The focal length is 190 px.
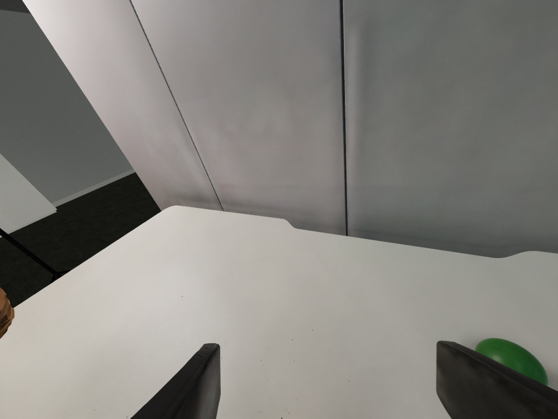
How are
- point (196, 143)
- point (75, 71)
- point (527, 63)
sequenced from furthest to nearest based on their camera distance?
point (75, 71) → point (196, 143) → point (527, 63)

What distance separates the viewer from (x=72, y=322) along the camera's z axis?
0.35 metres

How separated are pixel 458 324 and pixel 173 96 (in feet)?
2.20

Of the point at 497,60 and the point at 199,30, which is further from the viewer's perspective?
the point at 199,30

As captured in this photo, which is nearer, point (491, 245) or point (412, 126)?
point (412, 126)

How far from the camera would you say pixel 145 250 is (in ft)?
1.63

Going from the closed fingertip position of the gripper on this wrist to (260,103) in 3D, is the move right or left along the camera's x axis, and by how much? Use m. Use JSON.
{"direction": "left", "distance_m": 0.054}

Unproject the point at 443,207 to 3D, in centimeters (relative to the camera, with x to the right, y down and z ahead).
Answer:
(29.1, -0.4, 33.0)

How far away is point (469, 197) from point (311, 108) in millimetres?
301

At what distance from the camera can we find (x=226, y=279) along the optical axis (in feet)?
1.19

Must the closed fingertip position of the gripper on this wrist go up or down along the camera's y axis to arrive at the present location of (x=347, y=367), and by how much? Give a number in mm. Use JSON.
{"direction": "down", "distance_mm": 128}

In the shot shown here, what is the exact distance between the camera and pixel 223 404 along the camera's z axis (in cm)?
21.4

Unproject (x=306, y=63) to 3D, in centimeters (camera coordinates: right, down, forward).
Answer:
(4.4, -23.3, 29.8)

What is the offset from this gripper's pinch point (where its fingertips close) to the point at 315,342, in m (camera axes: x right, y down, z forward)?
(0.030, 0.118, 0.177)

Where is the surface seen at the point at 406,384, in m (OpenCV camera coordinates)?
(0.135, 0.185, 0.197)

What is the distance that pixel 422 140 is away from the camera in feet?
0.95

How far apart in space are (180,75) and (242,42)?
6.99 inches

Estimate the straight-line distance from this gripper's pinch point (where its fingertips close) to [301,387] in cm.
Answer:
20.5

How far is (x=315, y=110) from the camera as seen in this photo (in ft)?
1.09

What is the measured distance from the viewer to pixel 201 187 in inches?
24.06

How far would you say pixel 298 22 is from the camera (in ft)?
0.90

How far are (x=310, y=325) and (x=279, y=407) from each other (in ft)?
0.30

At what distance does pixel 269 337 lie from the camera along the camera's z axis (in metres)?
0.26

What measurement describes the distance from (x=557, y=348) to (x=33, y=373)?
27.04 inches

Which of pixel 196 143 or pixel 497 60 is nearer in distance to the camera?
pixel 497 60

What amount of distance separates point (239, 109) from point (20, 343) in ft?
1.96

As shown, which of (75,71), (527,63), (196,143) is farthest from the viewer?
(75,71)
